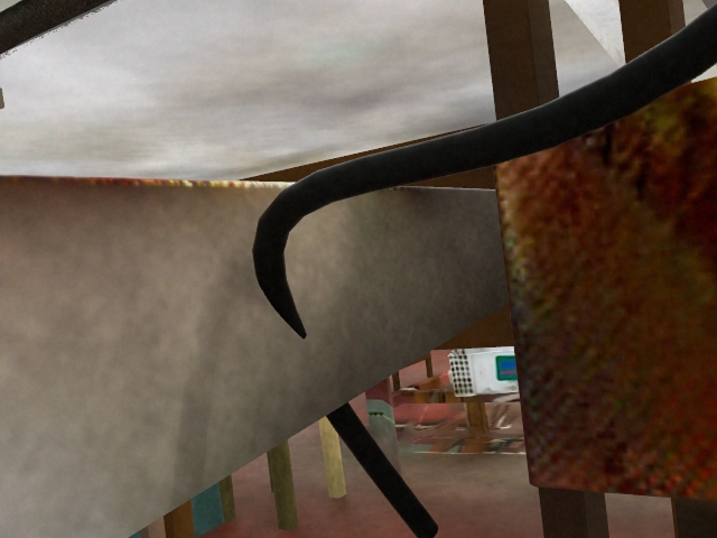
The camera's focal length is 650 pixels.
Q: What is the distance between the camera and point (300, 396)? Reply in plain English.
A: The camera is separated from point (300, 396) by 223 mm.
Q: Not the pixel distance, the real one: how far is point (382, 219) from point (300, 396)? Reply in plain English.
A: Between point (382, 219) and point (300, 396), the distance is 94 mm.
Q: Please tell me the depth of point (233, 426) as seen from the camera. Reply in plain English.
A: Looking through the camera, point (233, 426) is about 198 mm away.
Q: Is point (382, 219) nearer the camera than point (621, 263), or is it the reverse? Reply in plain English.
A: When point (382, 219) and point (621, 263) are compared by distance to the camera, the closer is point (621, 263).
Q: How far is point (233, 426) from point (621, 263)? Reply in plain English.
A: The vector from point (233, 426) to point (621, 263) has a length of 120 mm.
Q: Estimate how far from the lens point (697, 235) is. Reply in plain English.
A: From the lens, point (697, 235) is about 146 mm away.
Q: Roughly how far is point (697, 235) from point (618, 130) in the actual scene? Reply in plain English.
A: Point (697, 235) and point (618, 130) sit about 31 mm from each other.
